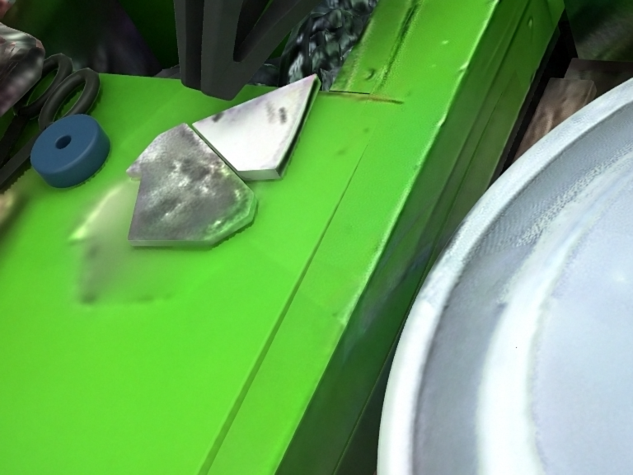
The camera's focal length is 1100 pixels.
The width across the blue tape roll @ [80, 138] works out to 1.2in.
